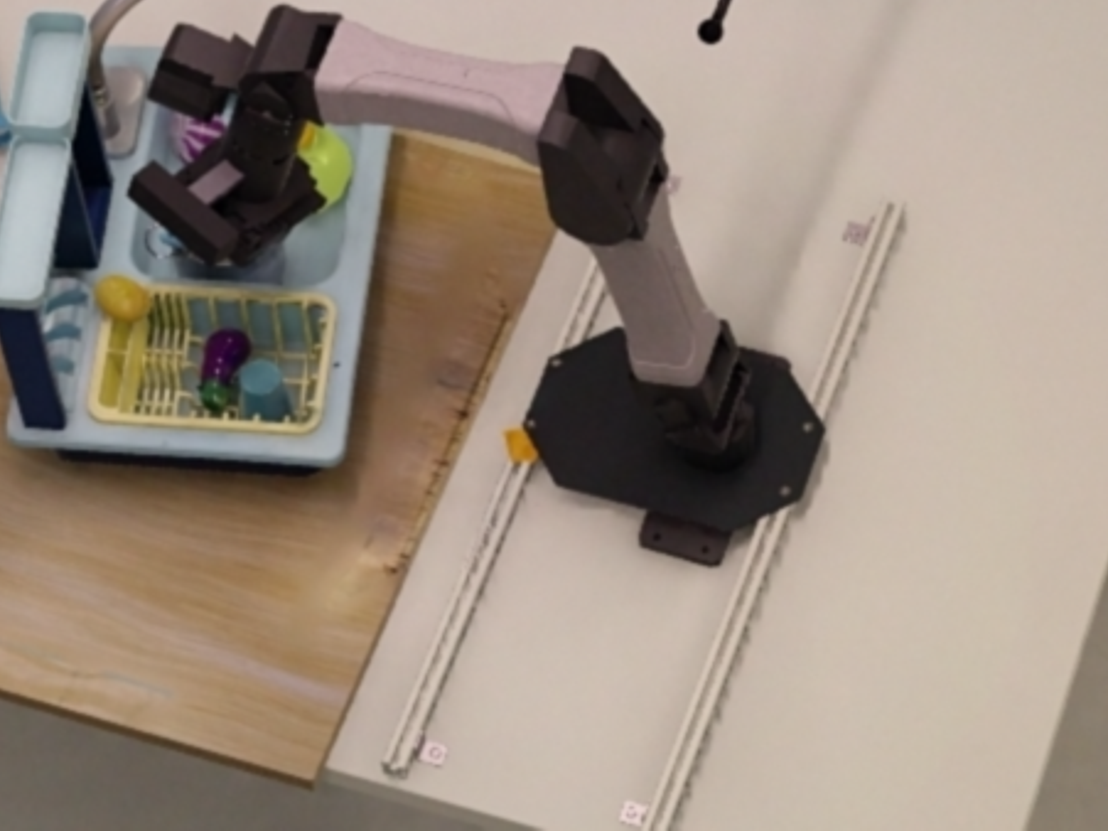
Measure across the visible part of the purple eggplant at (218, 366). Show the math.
Real size ~ 6.7 cm
Opposite edges: (201, 401), (237, 329)
Size in pixels = sqrt((237 - 201)**2 + (401 - 329)**2) = 80 px
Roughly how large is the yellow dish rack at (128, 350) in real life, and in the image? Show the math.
Real size ~ 18.7 cm
Opposite edges: (96, 351), (328, 366)
Size in pixels = sqrt((328 - 96)**2 + (366 - 351)**2) = 232 px
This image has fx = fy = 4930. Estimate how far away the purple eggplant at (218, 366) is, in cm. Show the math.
Depth = focal length * real size / size in pixels = 4930 * 6.7 / 80 = 412.9 cm
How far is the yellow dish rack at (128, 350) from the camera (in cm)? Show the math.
Depth = focal length * real size / size in pixels = 4930 * 18.7 / 232 = 397.4 cm
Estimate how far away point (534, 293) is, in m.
4.05
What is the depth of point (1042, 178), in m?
4.07
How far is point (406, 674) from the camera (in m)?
3.87
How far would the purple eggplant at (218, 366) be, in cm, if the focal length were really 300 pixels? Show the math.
Depth = focal length * real size / size in pixels = 300 * 6.7 / 80 = 25.1 cm
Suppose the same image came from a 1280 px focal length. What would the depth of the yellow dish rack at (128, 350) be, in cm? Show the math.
Depth = focal length * real size / size in pixels = 1280 * 18.7 / 232 = 103.2 cm
